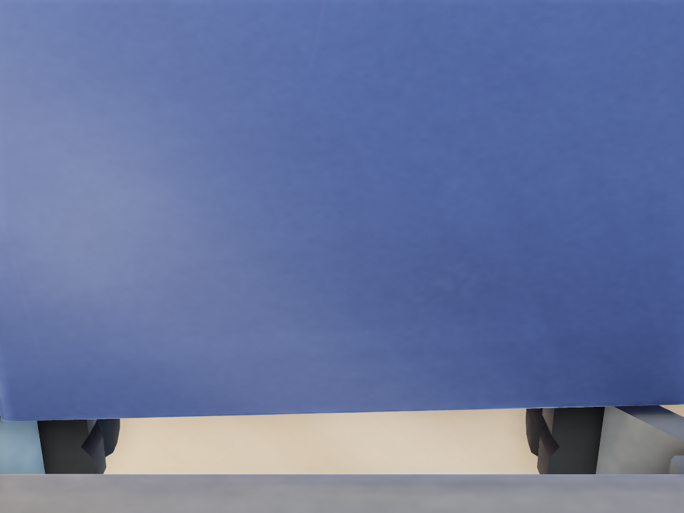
Can you tell how far the spot at 144,249 is from the camera (centimeters)? Leave out the unit.
Answer: 11.4
I'd like the distance from the camera to the spot at 409,191. (in centimeters) Leave out the unit.
Answer: 11.2
Range to the spot at 99,489 (centimeters)? Leave out the unit.
Answer: 9.5
Depth estimate for the spot at 153,328, please. (in centimeters) Leave out the unit.
Answer: 11.9
closer one? the spot at 397,369 / the spot at 184,465
Answer: spot at 397,369
